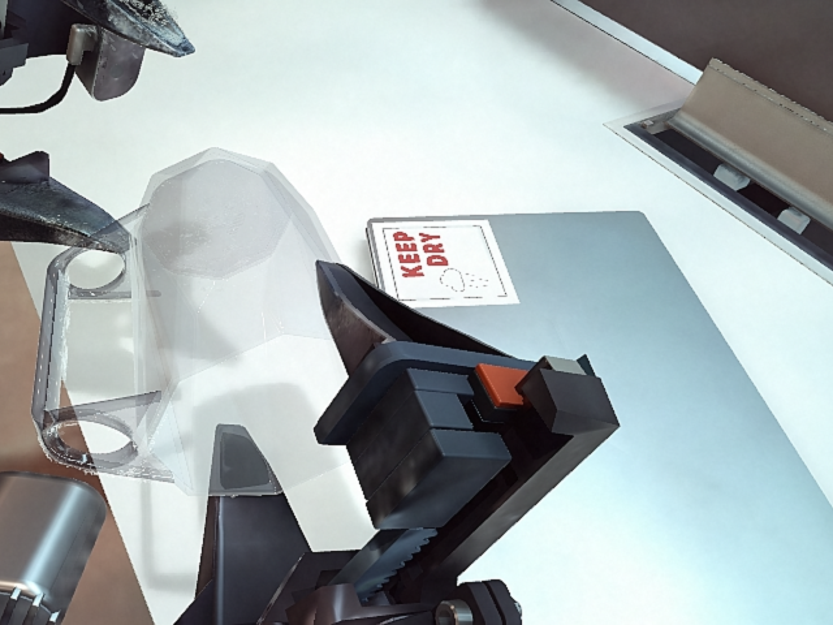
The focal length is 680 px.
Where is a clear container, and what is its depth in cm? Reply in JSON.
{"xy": [231, 310], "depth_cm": 18.3}
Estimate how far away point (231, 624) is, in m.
0.198
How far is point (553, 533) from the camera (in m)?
0.354
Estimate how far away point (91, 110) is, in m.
0.638
